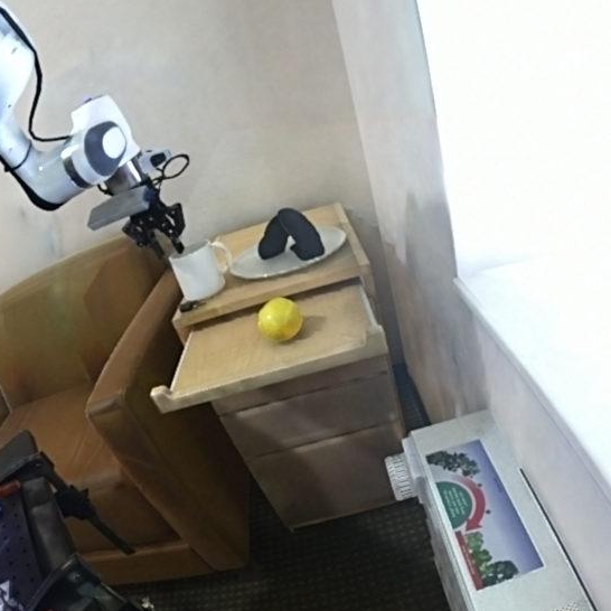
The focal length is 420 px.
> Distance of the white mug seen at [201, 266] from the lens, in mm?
825 mm
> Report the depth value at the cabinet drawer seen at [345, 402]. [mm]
888 mm
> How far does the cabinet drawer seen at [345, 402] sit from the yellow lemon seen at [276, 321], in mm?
326 mm
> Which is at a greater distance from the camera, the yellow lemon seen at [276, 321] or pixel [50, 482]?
the yellow lemon seen at [276, 321]
